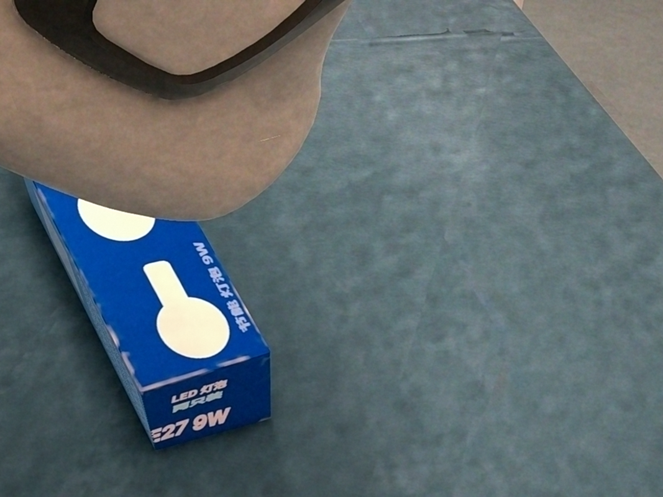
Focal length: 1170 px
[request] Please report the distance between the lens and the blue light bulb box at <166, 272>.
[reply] about 476 millimeters
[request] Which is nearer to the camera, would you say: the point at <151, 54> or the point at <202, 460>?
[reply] the point at <151, 54>
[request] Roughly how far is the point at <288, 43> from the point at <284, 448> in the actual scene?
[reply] about 211 millimeters
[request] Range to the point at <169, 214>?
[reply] about 365 millimeters
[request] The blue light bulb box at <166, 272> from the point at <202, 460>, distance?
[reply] about 77 millimeters
